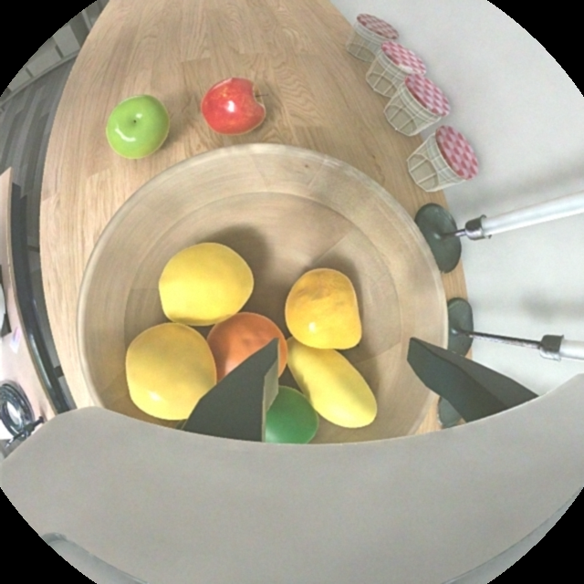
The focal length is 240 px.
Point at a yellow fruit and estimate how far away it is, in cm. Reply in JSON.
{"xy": [327, 301], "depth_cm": 19.3}
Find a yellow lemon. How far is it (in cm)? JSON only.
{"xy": [187, 281], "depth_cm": 16.1}
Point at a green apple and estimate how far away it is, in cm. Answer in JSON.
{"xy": [138, 121], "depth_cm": 18.0}
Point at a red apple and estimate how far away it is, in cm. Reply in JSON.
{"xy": [229, 109], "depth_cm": 20.4}
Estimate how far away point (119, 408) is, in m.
0.15
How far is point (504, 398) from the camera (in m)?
0.06
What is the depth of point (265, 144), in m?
0.16
